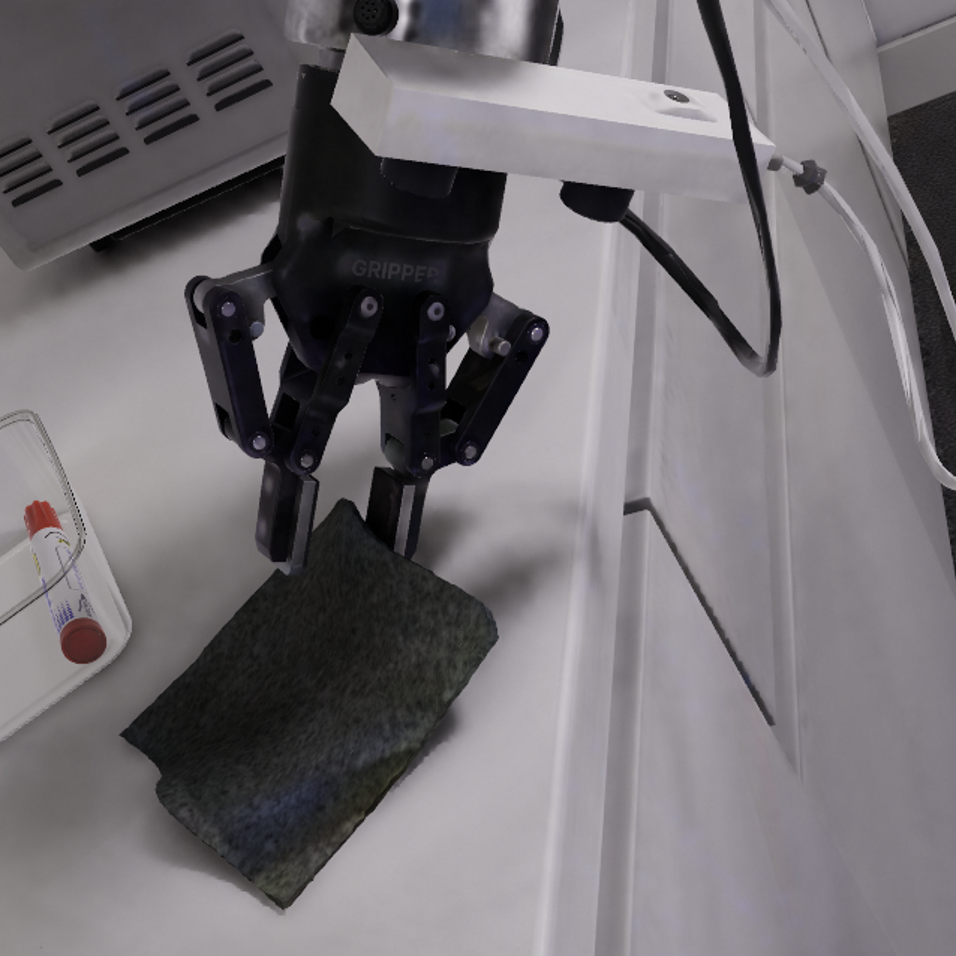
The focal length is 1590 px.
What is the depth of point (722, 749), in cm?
67.3
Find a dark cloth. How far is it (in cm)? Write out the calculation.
Location: (361, 685)
Edge pixels: (193, 833), (424, 568)
Span in pixels = sqrt((424 - 193)^2 + (833 - 568)^2) = 352 px
Real span: about 12.2 cm
Depth = focal length * real span / span in pixels = 1590 * 12.2 / 352 = 55.1 cm
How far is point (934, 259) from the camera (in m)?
0.358
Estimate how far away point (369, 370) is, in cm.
54.9
